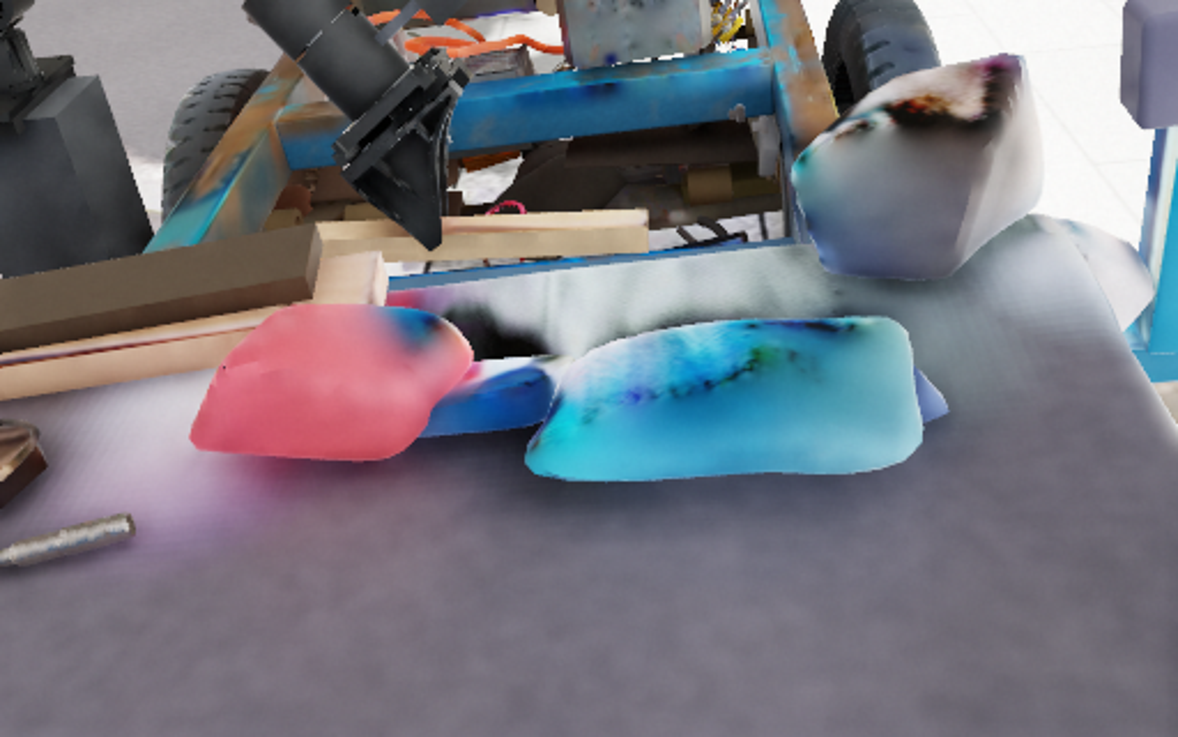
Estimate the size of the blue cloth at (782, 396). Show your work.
Physical size ≈ 13.4 cm
Edges: (550, 405), (915, 392)
Size in pixels = √((915 − 550)² + (405 − 392)²) = 365 px
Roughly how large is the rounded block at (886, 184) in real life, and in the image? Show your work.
Physical size ≈ 11.0 cm
Edges: (798, 205), (1044, 148)
Size in pixels = √((1044 − 798)² + (205 − 148)²) = 253 px
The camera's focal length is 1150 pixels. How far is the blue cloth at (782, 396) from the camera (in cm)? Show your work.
Depth = focal length × physical size ÷ size in pixels = 1150 × 13.4 ÷ 365 = 42.2 cm
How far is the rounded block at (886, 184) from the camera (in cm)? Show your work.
Depth = focal length × physical size ÷ size in pixels = 1150 × 11.0 ÷ 253 = 50.0 cm
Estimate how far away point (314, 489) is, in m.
0.466
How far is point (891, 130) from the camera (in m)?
0.491
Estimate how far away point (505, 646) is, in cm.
38.2
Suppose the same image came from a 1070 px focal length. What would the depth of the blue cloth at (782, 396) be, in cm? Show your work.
Depth = focal length × physical size ÷ size in pixels = 1070 × 13.4 ÷ 365 = 39.3 cm
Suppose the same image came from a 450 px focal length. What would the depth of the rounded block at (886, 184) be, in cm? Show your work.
Depth = focal length × physical size ÷ size in pixels = 450 × 11.0 ÷ 253 = 19.6 cm
